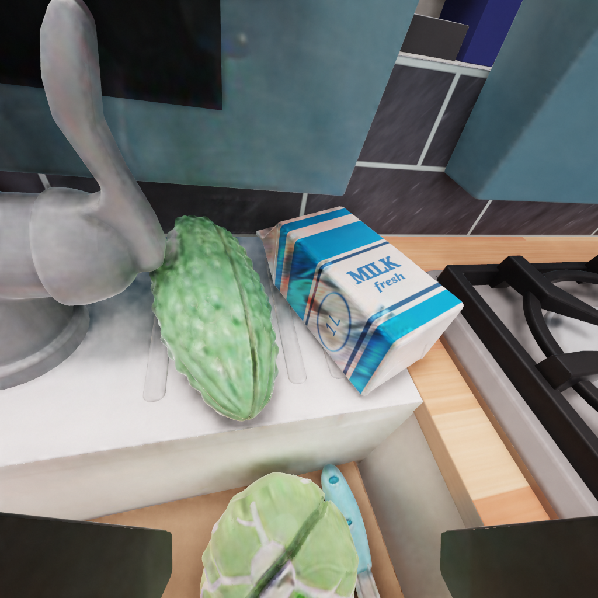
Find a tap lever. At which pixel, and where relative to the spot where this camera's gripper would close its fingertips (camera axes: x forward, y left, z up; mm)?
(70, 267), offset (2, 66, 77)

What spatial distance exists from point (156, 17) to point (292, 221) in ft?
0.247

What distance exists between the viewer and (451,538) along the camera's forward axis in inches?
2.96

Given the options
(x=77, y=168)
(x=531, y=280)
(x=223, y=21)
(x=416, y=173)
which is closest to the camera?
(x=223, y=21)

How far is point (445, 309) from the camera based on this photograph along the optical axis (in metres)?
0.105

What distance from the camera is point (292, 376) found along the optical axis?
12.2cm

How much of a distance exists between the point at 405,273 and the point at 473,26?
1.492m

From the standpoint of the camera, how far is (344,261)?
4.60 inches

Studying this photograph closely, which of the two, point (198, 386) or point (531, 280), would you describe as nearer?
point (198, 386)

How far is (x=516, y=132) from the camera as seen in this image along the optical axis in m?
0.132

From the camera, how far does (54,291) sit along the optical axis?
0.085m

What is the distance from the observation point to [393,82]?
139 millimetres

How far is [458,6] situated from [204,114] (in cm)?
160.9

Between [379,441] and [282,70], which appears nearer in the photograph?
[282,70]

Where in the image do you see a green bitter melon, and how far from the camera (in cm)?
[216,341], 9.0 cm

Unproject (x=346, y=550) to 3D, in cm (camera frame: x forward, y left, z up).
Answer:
(11.4, -1.8, -9.6)

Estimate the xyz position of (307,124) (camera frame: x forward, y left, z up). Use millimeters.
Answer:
(110, -3, 64)

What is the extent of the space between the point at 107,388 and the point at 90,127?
0.086 m

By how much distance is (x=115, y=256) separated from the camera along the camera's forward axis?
90mm
